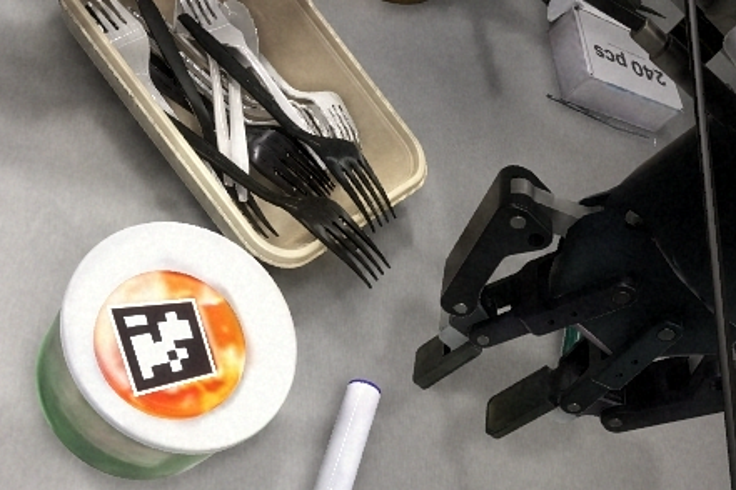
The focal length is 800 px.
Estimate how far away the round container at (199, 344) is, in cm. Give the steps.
Real size ≈ 6.3 cm
Edge pixels: (93, 345), (244, 345)
Apparent size = 244 - 93 = 151 px
Distance = focal length · real size / apparent size = 800 · 6.3 / 151 = 33.4 cm
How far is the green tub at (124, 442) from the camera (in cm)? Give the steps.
Real size ≈ 11.6 cm
Edge pixels: (41, 408), (277, 286)
Apparent size = √((277 - 41)² + (408 - 286)²) = 266 px
Distance = focal length · real size / apparent size = 800 · 11.6 / 266 = 34.9 cm
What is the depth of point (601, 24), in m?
0.699
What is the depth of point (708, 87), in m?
0.244
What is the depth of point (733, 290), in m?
0.255
